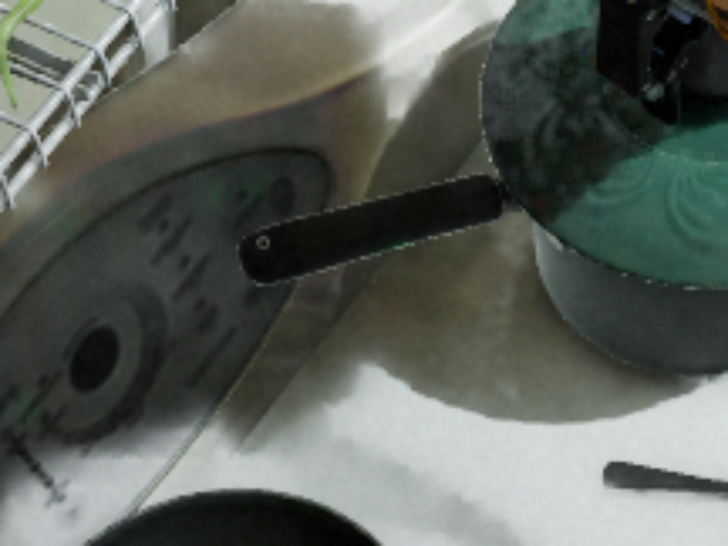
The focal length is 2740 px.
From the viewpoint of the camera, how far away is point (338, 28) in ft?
4.948

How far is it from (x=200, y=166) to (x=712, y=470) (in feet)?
1.006

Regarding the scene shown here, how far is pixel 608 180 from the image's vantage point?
4.494ft

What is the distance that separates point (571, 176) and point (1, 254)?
0.940 feet

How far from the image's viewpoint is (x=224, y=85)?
4.778ft

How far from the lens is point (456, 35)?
1.526 meters

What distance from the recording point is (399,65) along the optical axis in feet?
4.911

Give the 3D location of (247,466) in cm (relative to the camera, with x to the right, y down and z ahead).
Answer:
(-6.1, 10.2, 144.0)

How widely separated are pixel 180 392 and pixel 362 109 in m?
0.189

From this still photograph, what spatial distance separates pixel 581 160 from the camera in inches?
54.28

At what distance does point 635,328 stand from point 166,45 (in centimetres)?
62.2

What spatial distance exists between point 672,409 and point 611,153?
0.487 feet

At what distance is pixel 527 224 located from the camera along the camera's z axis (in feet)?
4.959

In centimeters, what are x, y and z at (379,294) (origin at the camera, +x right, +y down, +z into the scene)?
(0.8, 1.2, 149.5)

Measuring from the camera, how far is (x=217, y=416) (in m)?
1.435

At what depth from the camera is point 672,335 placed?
1.411 m

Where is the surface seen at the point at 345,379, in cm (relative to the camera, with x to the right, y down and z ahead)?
(-1.0, 5.7, 146.5)

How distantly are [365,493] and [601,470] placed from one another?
12.3 cm
